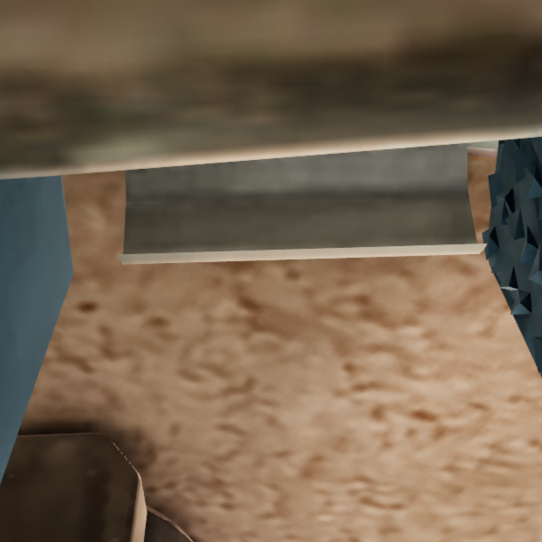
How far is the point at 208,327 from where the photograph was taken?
0.154 metres

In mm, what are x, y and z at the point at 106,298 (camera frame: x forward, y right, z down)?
(150, -26, 4)

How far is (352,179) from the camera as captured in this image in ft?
0.278

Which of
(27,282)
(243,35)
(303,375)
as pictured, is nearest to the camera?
(243,35)

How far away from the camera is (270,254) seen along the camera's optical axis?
0.260 ft

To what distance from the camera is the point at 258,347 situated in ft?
0.512

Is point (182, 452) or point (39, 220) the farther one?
point (182, 452)

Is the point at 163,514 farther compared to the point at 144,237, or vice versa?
the point at 163,514

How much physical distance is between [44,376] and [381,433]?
0.057 meters

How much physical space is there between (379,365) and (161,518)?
0.050m

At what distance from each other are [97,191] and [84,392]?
3.8 centimetres

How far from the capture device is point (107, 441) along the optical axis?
161 mm

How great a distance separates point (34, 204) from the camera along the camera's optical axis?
83 mm

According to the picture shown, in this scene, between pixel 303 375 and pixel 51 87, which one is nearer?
pixel 51 87

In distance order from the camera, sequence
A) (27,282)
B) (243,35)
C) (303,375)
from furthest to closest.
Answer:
(303,375), (27,282), (243,35)

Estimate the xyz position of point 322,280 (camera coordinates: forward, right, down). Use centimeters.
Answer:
(14.9, 0.8, 0.1)

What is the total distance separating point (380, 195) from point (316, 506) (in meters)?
0.101

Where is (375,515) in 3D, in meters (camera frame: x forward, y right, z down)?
(0.175, 0.019, 0.044)

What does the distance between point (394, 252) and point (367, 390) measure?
8.4 centimetres

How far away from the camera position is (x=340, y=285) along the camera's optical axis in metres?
0.150

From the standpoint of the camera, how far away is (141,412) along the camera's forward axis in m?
0.163

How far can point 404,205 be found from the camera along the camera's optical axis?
0.276ft

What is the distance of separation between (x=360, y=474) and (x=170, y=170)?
98 mm
